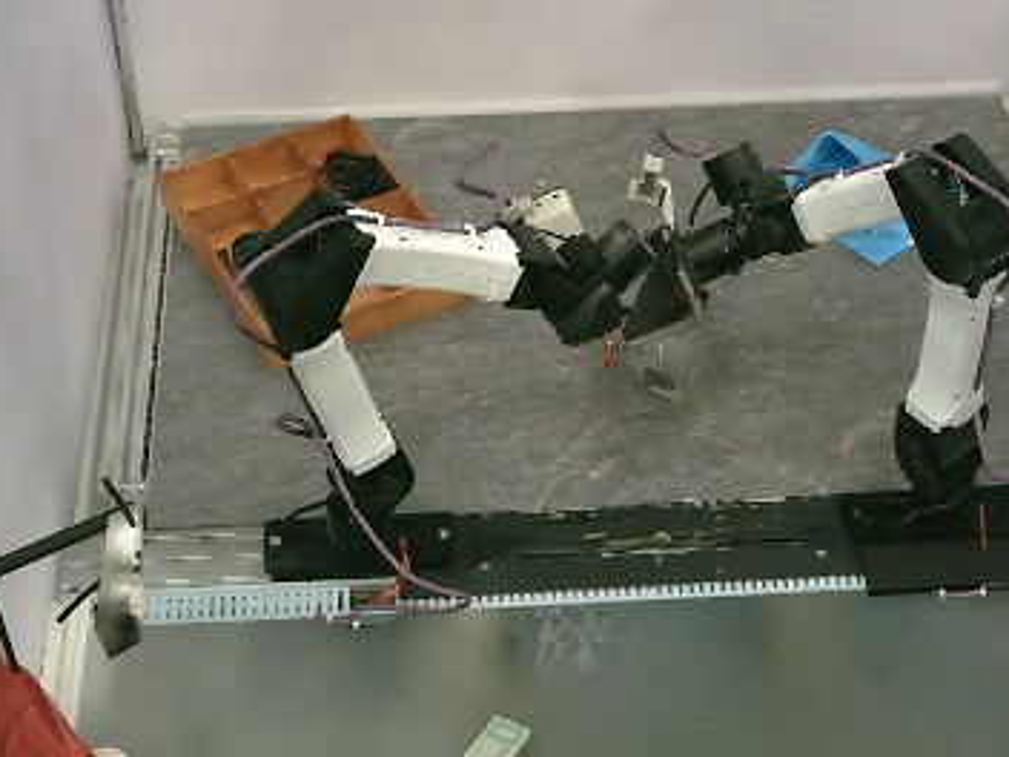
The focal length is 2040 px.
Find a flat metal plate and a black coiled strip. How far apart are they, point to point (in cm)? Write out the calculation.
Flat metal plate: pixel (643, 356), depth ≈ 228.8 cm
Black coiled strip: pixel (354, 167), depth ≈ 252.0 cm
Difference across the image ≈ 41.7 cm
Depth difference = 252.0 − 228.8 = 23.2 cm
Total distance = √(difference across the image² + depth difference²) = √(41.7² + 23.2²) = 47.7 cm
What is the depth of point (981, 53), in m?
2.73
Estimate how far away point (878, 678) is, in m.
2.02
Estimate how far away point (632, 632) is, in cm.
205.6
